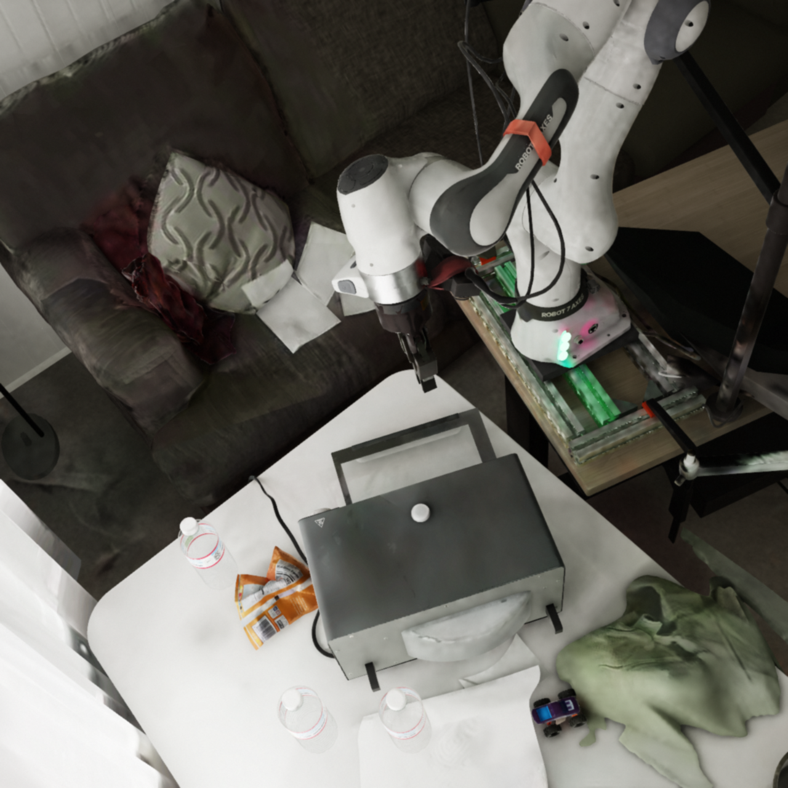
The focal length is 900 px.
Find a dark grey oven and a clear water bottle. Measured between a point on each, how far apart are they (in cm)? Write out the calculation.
Dark grey oven: at (411, 592), depth ≈ 129.5 cm
Clear water bottle: at (313, 716), depth ≈ 126.1 cm
Gap in the image plane ≈ 21.5 cm
Depth gap = 129.5 - 126.1 = 3.4 cm
Distance = sqrt(gap in the image plane^2 + depth gap^2) = sqrt(21.5^2 + 3.4^2) = 21.8 cm
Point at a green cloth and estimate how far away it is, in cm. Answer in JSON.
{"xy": [683, 671], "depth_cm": 131.2}
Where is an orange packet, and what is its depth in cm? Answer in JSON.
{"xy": [274, 603], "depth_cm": 149.3}
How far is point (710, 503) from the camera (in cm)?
212.4
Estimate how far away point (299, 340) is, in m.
2.26
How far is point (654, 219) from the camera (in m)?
1.92
